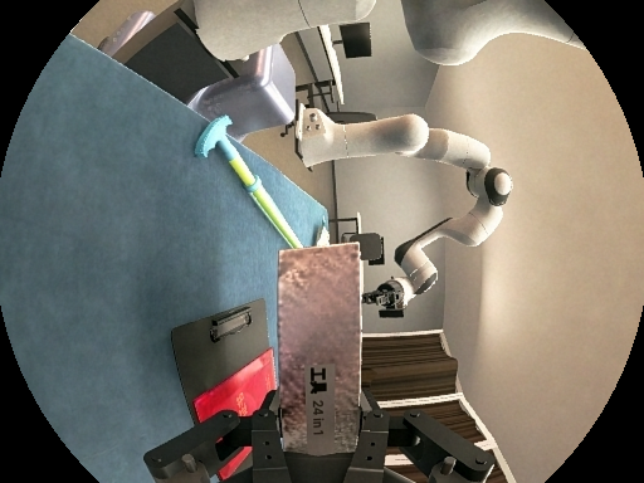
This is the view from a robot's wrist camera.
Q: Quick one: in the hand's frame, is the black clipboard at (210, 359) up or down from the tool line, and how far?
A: 2.1cm down.
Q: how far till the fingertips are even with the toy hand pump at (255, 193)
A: About 18.4cm.
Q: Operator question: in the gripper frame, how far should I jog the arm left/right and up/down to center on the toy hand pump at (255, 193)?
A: 10.3cm left / 21.4cm up.
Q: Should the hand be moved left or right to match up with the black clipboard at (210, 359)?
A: Left.
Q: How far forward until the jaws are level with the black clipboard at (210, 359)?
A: About 10.3cm.
